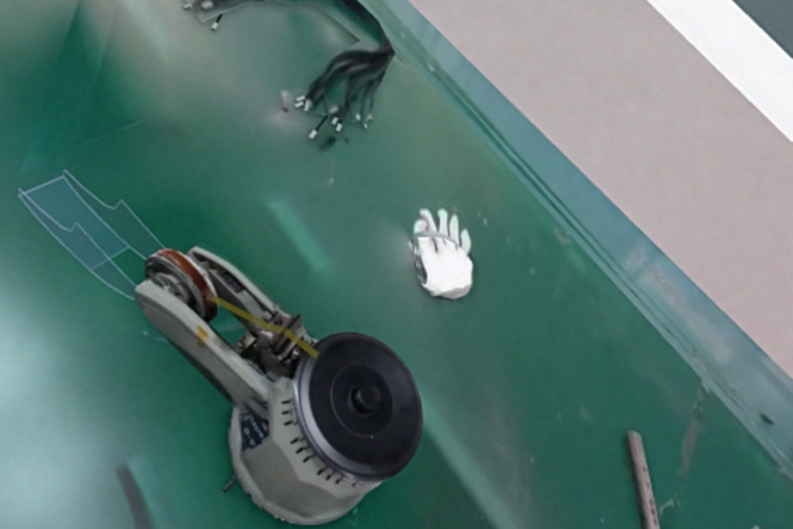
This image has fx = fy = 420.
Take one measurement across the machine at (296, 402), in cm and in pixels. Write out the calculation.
Real span ≈ 26.9 cm
Edges: (193, 248), (361, 497)
Span in pixels = √((361 − 193)² + (497 − 248)²) = 300 px
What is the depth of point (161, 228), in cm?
51.0
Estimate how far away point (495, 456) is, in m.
0.542
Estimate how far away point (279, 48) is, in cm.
82.1
